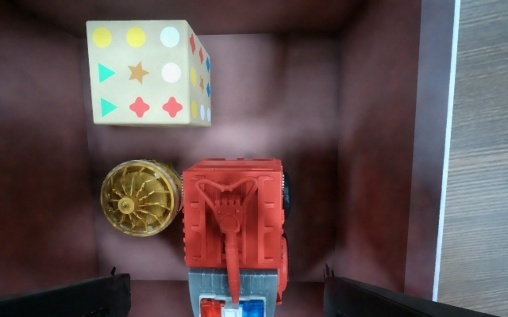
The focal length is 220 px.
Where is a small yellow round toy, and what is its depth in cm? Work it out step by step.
Position in the image: (138, 208)
Endpoints: (142, 159), (142, 236)
Apparent span = 236 - 159 = 77 px
Physical span ≈ 5.0 cm
Distance from the camera = focal length * physical span / apparent span = 220 * 5.0 / 77 = 14.3 cm
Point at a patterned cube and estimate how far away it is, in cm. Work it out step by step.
Position in the image: (160, 88)
Endpoints: (148, 20), (149, 127)
Apparent span = sqrt((149 - 148)^2 + (127 - 20)^2) = 107 px
Physical span ≈ 5.1 cm
Distance from the camera = focal length * physical span / apparent span = 220 * 5.1 / 107 = 10.5 cm
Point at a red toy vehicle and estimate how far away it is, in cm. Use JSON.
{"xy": [251, 241], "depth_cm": 9.6}
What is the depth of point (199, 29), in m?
0.143
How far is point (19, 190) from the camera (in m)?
0.116
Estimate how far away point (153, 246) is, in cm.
16.8
